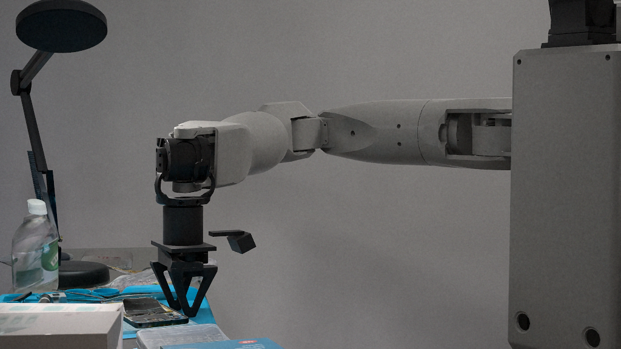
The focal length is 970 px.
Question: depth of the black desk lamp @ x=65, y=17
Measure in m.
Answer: 1.37

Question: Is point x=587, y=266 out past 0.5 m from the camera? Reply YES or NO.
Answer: YES

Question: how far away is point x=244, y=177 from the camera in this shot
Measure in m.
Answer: 1.48

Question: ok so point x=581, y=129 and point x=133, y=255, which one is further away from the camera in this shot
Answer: point x=133, y=255

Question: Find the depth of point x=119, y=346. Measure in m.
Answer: 0.74

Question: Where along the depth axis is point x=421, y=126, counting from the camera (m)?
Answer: 1.60

